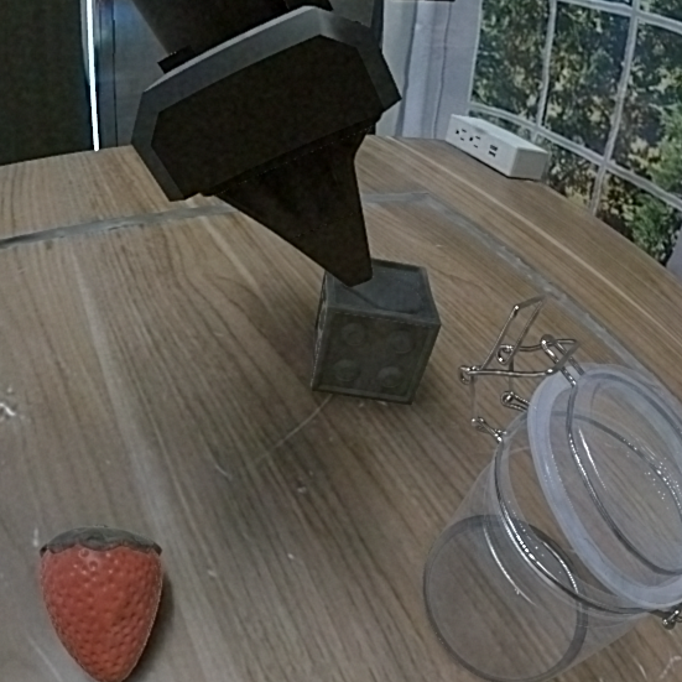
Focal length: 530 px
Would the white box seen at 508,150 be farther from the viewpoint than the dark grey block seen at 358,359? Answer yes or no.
yes
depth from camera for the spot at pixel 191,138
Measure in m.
0.110
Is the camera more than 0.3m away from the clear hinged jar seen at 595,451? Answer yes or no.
no
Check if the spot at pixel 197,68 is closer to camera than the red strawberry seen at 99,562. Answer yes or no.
yes
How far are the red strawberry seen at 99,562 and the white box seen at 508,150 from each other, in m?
0.694
